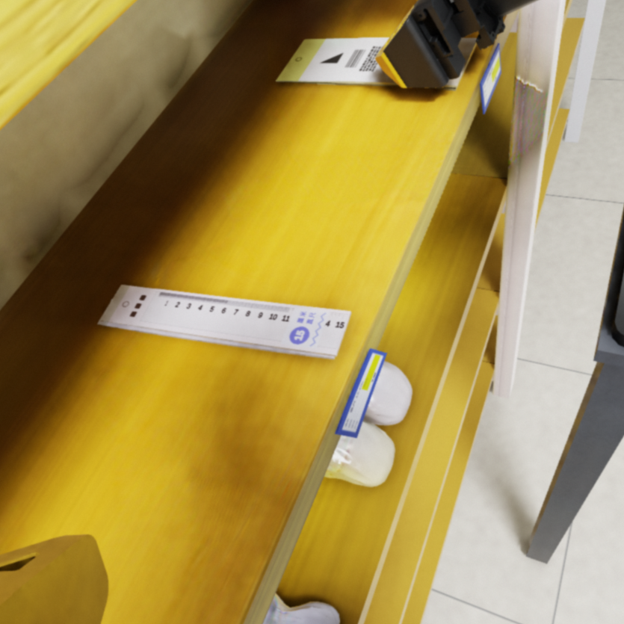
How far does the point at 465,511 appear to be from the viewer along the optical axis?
1.16 m

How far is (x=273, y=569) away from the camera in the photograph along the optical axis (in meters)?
0.29

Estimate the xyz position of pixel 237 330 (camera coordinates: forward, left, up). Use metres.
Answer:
(0.376, 0.052, -0.014)

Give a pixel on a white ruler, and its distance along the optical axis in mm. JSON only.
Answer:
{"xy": [300, 329], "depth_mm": 361}

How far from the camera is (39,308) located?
1.477 ft

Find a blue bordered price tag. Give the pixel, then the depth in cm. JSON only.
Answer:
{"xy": [345, 427], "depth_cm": 33.6}

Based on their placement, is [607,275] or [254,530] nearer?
[254,530]

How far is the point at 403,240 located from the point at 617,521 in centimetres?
101.3

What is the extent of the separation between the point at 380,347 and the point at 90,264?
0.35m

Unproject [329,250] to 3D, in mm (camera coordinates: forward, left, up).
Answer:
(408, -14, 46)

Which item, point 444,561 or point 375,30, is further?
point 444,561

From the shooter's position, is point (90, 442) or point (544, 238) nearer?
point (90, 442)

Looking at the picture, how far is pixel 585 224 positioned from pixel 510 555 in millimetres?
975

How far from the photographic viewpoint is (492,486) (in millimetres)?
1172

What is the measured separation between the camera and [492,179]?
0.80m

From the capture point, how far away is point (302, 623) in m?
0.48

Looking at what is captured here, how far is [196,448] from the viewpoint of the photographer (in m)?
0.34

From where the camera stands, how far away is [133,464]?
341 mm

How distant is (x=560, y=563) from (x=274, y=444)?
1.00m
